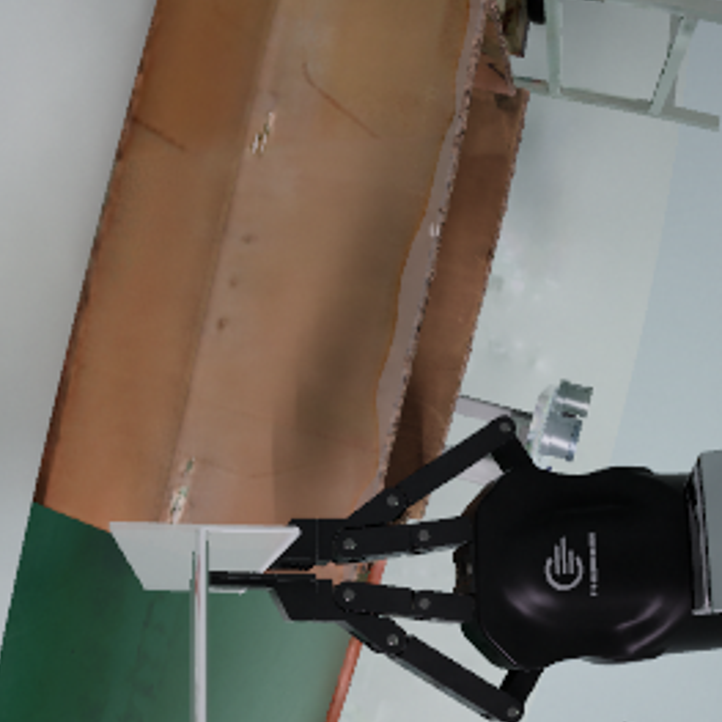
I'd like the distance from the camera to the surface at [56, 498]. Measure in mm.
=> approximately 537mm
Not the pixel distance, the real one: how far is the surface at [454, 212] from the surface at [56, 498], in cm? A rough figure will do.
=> approximately 42cm
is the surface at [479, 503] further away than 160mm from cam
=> yes
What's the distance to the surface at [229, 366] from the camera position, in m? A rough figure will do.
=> approximately 0.51m
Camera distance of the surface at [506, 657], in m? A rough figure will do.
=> approximately 0.30m
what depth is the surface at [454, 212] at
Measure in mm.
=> approximately 761mm
